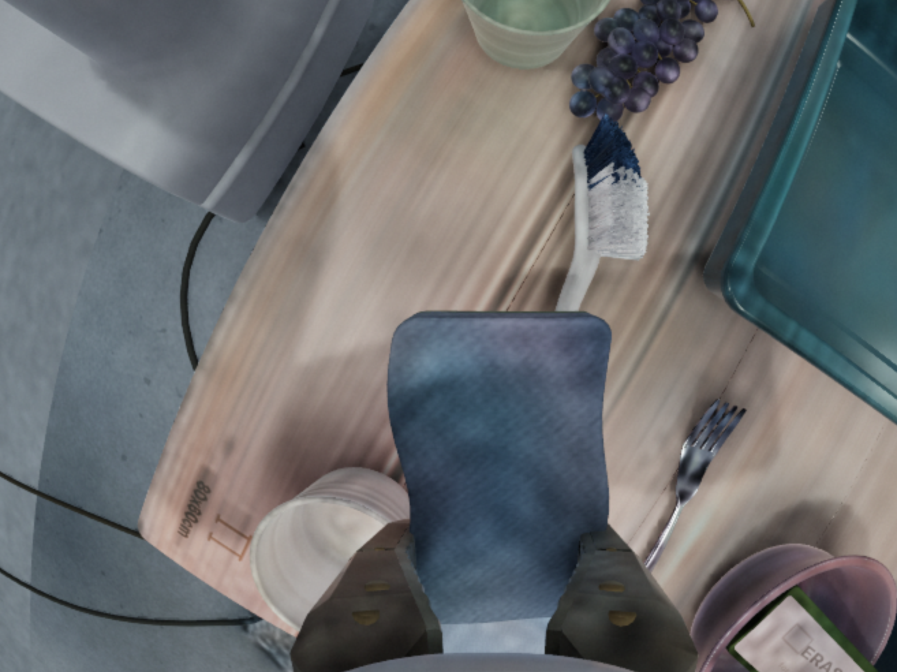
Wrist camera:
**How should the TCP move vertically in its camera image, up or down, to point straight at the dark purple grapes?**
up

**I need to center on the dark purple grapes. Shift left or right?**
right

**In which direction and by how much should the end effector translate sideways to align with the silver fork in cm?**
right: 12.5 centimetres

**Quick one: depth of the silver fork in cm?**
31.8 centimetres

